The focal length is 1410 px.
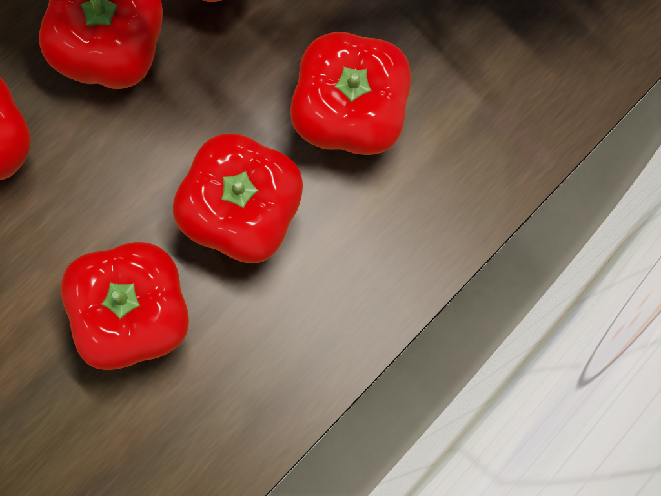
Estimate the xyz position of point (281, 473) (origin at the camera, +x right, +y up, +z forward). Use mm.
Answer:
(-33, -149, 935)

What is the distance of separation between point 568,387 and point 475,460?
0.437 feet

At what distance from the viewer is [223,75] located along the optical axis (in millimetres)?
987

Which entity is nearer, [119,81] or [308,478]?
[119,81]

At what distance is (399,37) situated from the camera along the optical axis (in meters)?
0.997

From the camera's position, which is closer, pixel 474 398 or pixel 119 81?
pixel 119 81

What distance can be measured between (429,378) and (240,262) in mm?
769

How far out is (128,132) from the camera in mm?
976

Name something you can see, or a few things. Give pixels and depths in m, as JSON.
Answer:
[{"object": "red pepper", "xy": [349, 74], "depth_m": 0.897}]

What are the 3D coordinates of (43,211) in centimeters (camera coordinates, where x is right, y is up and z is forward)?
(-19.6, 2.5, 96.4)

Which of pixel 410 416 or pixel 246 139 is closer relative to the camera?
pixel 246 139

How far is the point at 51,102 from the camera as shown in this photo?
97.9cm

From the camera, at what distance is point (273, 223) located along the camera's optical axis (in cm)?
87.9

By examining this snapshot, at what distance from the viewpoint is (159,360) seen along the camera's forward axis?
3.105 ft

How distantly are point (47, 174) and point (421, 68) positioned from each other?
0.271 m

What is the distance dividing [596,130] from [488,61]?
0.090 m

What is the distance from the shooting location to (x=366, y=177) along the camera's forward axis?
976 mm

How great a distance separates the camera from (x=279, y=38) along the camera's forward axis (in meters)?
0.994
